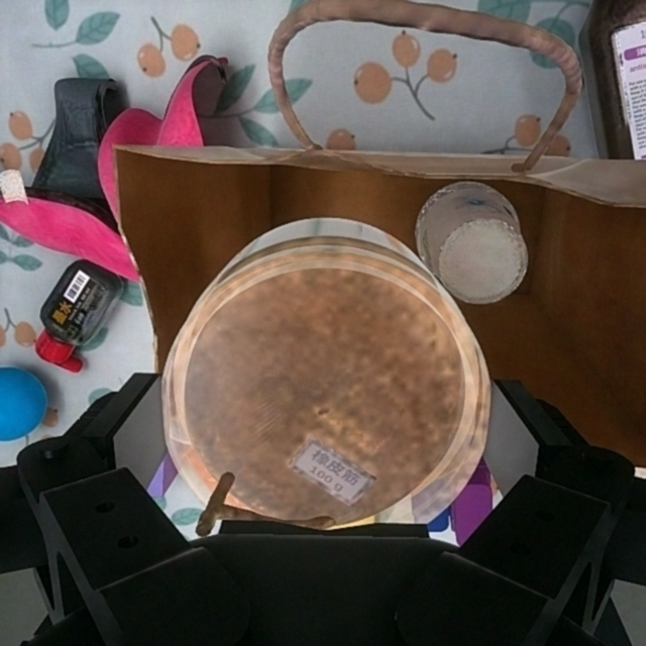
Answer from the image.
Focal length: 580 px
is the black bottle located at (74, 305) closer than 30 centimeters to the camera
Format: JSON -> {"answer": false}
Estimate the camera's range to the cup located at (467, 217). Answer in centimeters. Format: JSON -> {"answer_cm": 34.2}
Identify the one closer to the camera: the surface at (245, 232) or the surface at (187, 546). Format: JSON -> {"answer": "surface at (187, 546)"}
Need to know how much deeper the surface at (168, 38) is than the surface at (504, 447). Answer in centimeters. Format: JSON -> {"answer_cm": 29.0}
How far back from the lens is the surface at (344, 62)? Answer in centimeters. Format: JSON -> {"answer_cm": 41.2}
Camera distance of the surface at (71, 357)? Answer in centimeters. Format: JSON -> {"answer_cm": 50.7}
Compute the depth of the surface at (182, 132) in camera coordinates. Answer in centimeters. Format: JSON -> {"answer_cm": 34.1}
